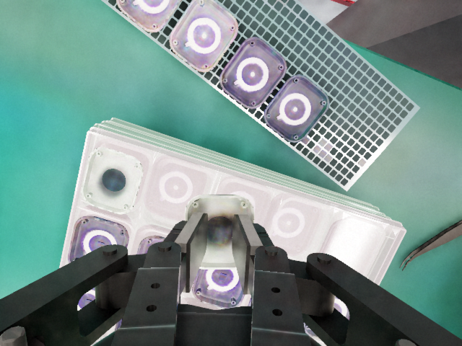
| gripper opening for the whitish rounded-square housing near <107, 176> | 3.6 centimetres. |
| farther item, the whitish rounded-square housing near <107, 176> vs the black tweezers | The black tweezers. |
| the rounded-square plastic housing near <205, 33> depth (from camera) | 21.3 centimetres. |
